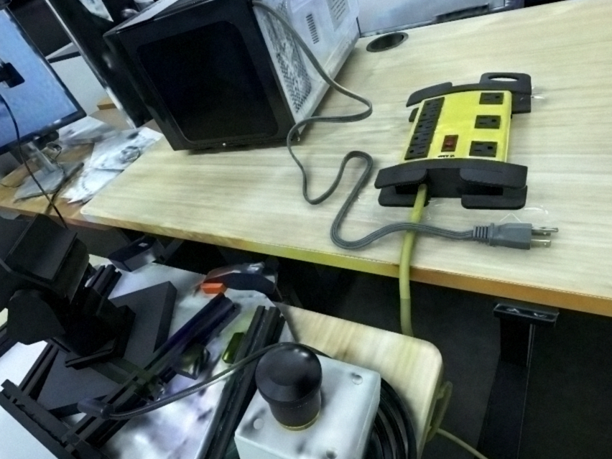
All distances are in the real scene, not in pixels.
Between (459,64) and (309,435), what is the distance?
685 mm

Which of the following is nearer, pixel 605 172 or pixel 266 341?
pixel 266 341

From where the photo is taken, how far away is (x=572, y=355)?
1077 millimetres

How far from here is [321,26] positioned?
2.166 ft

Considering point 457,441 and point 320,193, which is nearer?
point 320,193

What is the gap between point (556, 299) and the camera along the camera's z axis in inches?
14.15

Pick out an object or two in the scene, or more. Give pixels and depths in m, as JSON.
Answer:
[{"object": "gray plug", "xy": [498, 233], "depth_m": 0.394}, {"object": "grey cable", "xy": [369, 240], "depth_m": 0.439}, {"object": "emergency stop button", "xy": [317, 447], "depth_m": 0.237}]

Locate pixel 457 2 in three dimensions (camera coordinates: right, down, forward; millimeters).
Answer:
(388, -583, 1005)

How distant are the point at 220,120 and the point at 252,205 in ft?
0.626

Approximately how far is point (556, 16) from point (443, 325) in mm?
867

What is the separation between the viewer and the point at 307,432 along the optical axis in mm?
245

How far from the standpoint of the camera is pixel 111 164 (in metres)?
1.076

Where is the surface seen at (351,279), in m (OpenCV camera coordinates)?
(0.170, 0.190, 1.491)

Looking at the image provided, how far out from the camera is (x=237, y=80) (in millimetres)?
608

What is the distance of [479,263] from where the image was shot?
394 mm

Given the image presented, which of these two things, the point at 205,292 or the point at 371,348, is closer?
the point at 371,348

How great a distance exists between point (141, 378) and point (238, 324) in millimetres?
111

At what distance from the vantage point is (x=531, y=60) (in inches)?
25.06
